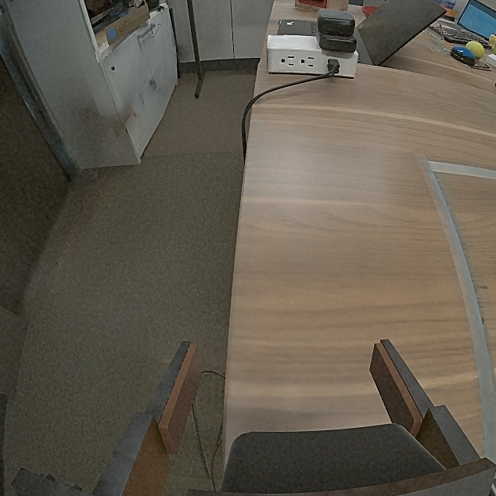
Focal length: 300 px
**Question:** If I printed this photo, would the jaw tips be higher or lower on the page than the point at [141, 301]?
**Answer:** lower

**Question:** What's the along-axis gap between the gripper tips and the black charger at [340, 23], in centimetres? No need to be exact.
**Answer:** about 32 centimetres

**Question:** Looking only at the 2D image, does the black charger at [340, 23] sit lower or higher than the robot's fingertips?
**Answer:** higher

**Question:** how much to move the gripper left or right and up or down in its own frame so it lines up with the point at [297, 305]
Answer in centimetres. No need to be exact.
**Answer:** right by 1 centimetre, down by 3 centimetres

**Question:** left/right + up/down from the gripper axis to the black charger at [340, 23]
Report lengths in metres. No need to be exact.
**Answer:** right by 0.09 metres, up by 0.29 metres

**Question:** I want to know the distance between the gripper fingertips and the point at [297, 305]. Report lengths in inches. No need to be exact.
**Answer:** about 5 inches

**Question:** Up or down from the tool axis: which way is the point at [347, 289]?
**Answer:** down

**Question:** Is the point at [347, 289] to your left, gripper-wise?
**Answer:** no

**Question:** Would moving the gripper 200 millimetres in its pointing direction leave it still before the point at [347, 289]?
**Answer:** no

